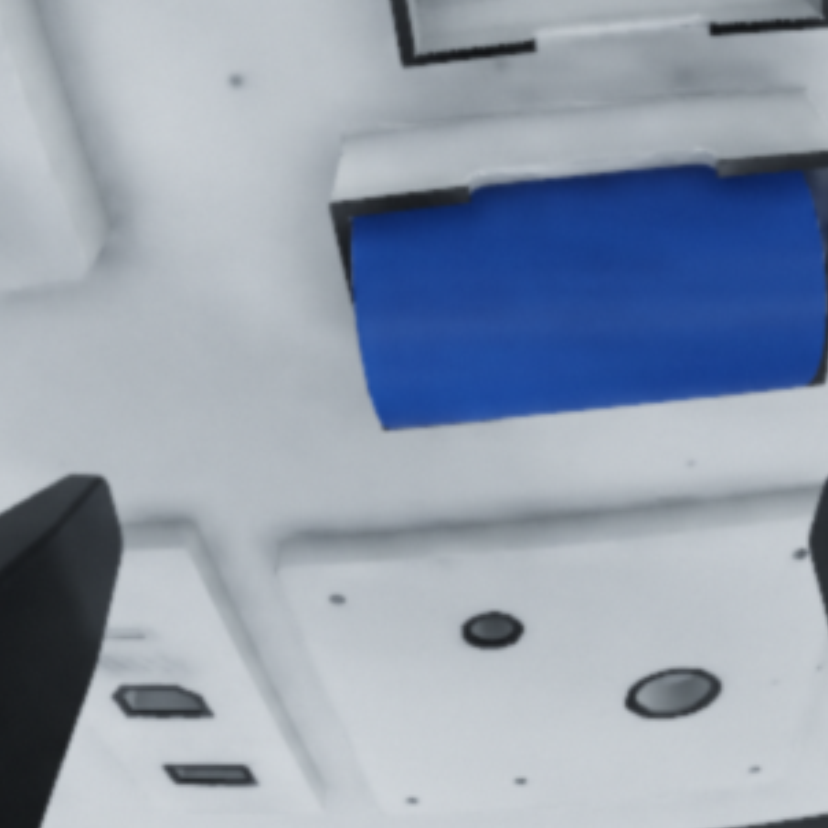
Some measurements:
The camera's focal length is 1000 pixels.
What gripper opening do I need for the large blue cylinder at pixel (x=714, y=261) (centimeters)? Use a full sentence.
Side to side, the width of the large blue cylinder at pixel (x=714, y=261) is about 3.0 cm.
Okay, and how long is the large blue cylinder at pixel (x=714, y=261) (centimeters)? Use a full sentence.
Lengthwise, the large blue cylinder at pixel (x=714, y=261) comes in at around 5.8 cm.
From this vantage point, how far off is the large blue cylinder at pixel (x=714, y=261) (centimeters)? Use a full sentence.
The large blue cylinder at pixel (x=714, y=261) has a depth from the camera of 11.6 cm.
